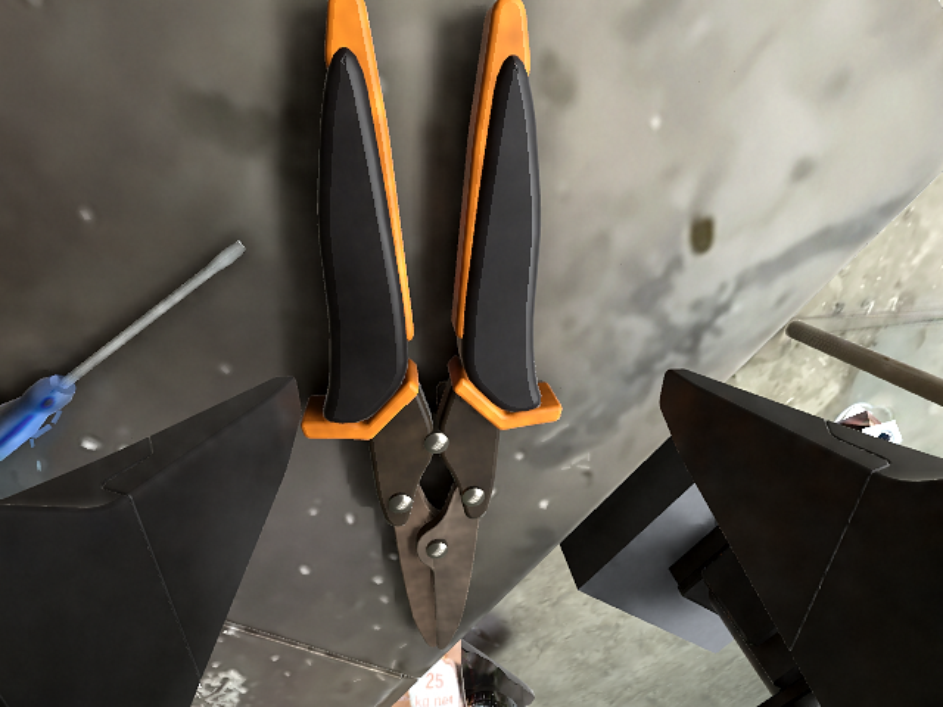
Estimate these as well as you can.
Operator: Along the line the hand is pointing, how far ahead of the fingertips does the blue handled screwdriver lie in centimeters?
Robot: 5.1 cm.
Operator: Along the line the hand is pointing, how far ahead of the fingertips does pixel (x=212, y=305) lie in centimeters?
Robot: 7.0 cm.
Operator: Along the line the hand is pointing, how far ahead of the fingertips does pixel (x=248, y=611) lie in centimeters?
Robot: 7.0 cm.
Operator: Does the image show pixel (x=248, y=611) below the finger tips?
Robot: Yes.
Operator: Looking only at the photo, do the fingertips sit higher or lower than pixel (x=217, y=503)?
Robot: Higher.
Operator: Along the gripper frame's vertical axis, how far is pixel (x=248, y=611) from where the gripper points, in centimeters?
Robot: Down by 16.6 cm.
